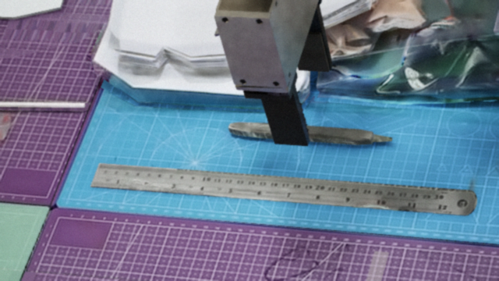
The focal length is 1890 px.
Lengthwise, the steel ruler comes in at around 33 cm.
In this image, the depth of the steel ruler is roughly 158 cm.
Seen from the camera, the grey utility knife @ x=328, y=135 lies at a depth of 159 cm.
